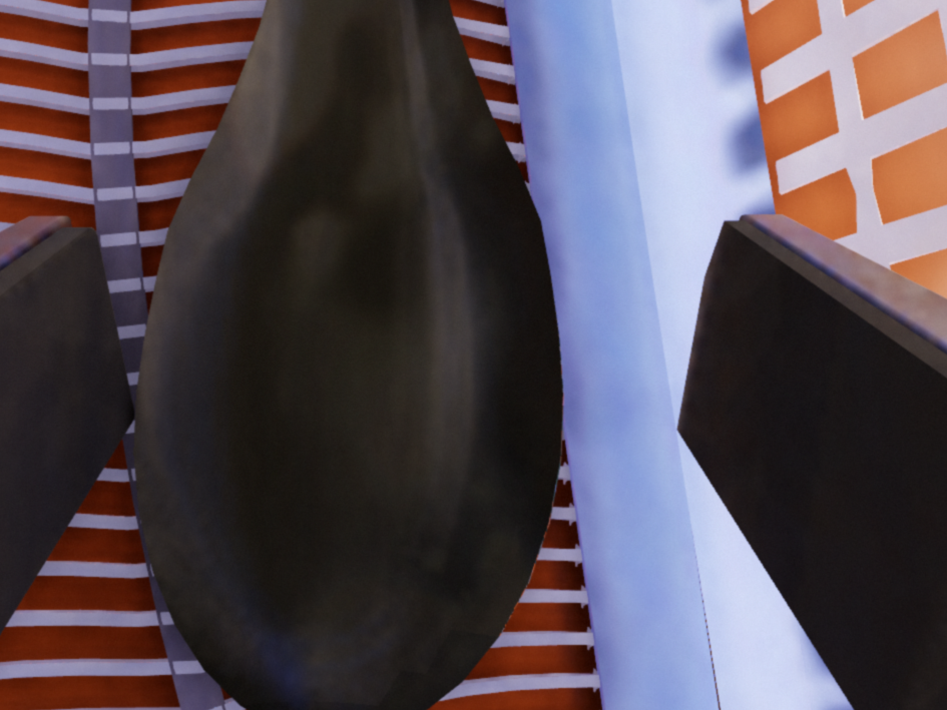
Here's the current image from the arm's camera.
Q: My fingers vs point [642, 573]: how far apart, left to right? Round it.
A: right by 0.03 m
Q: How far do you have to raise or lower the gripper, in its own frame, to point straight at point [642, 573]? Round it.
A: down by 0.04 m
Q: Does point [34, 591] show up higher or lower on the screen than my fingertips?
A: lower
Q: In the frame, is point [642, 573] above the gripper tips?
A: no
